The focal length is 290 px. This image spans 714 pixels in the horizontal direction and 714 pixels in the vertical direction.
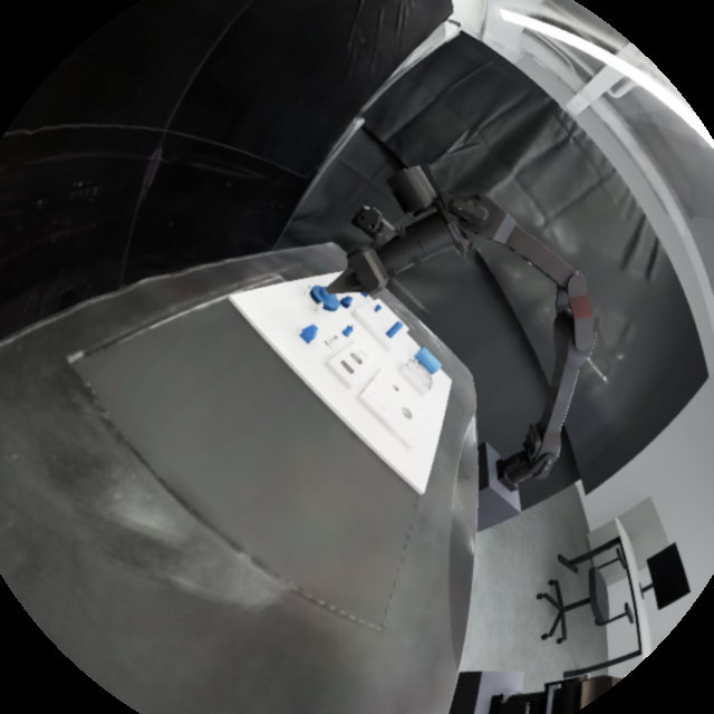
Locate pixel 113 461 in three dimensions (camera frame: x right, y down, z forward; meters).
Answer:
(-0.191, 0.082, 0.158)

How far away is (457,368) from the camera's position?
0.80m

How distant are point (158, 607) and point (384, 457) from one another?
30.8 centimetres

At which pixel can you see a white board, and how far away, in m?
(396, 394), 0.463 m

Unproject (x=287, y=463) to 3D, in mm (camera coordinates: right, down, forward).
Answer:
(-71, 108, 272)

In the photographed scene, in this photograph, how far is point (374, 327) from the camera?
0.56m

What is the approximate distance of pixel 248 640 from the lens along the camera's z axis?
0.423 ft

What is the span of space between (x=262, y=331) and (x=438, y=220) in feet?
0.93

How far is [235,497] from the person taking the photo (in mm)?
214

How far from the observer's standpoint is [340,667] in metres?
0.14

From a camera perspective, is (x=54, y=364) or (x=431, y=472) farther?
(x=431, y=472)

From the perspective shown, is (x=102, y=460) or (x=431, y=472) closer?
(x=102, y=460)

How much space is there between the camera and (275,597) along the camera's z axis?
0.17 meters

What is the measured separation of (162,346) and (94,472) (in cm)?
15.2

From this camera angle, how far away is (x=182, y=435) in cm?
21.7

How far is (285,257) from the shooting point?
562 mm

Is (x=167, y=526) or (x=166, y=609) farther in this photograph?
(x=167, y=526)

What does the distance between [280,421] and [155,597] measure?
0.719 feet
